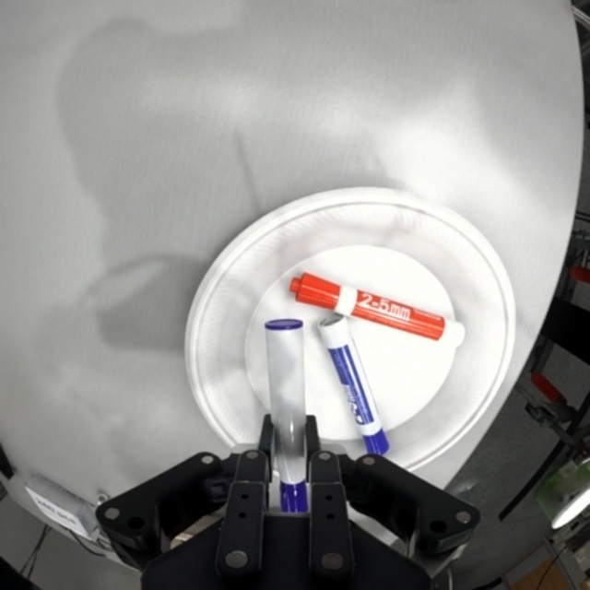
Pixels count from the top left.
the small white box seen at x=44, y=493–the green tub seen at x=551, y=496 distance ... 763 millimetres
depth to the white marker seen at x=288, y=427 ... 137 millimetres
range to the spot at x=313, y=292 ... 165 millimetres
